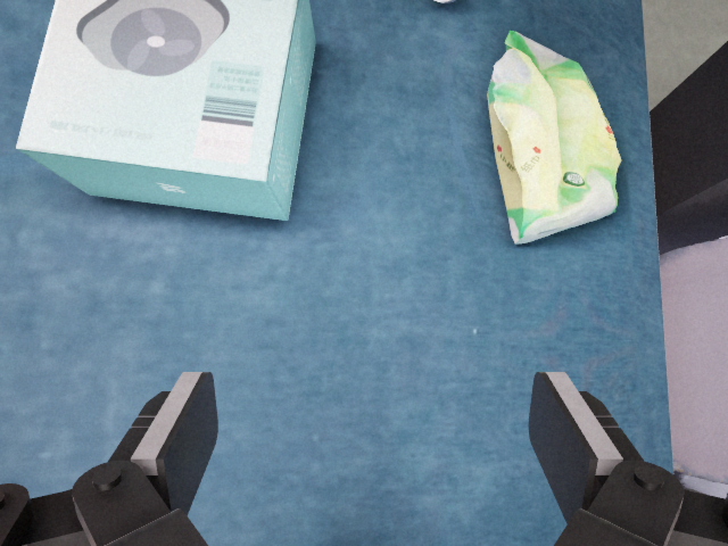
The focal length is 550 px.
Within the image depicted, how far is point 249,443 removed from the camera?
0.416 m

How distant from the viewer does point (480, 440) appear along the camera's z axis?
41.7 centimetres

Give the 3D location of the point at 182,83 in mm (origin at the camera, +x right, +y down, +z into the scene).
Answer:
(-121, -127, 367)

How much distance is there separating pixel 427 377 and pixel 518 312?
0.089 metres

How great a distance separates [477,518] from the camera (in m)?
0.407

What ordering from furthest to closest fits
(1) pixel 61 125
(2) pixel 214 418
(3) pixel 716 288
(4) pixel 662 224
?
(4) pixel 662 224 > (3) pixel 716 288 > (1) pixel 61 125 > (2) pixel 214 418

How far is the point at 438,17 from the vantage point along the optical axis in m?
0.478

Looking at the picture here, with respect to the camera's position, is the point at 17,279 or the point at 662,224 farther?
the point at 662,224

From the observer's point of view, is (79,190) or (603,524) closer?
(603,524)

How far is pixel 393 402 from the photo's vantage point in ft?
1.383

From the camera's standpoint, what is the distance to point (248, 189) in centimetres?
37.7

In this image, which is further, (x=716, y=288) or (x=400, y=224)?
(x=716, y=288)

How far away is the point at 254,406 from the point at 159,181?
7.12 inches

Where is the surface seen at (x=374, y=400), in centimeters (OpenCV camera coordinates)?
(0.8, 9.8, 42.2)

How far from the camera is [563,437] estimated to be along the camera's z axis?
12.4cm

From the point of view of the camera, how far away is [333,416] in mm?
420

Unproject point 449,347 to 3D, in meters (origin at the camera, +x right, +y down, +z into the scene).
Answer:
(0.067, 0.058, 0.429)

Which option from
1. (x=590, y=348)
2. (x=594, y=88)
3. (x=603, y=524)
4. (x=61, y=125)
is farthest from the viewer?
(x=594, y=88)

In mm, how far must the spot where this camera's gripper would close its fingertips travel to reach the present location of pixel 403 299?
283

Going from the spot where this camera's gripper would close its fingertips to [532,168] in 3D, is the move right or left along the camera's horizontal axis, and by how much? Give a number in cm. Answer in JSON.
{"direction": "right", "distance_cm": 12.1}

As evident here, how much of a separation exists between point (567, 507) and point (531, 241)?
343mm

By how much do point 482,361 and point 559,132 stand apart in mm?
190

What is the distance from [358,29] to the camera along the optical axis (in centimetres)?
47.7

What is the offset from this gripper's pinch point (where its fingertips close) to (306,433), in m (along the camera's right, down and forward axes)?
(-0.046, 0.090, 0.264)

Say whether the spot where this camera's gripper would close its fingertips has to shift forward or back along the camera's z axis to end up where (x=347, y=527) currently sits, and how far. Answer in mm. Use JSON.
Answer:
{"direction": "forward", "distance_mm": 252}

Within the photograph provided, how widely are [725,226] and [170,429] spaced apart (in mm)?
799

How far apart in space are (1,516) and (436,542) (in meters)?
0.366
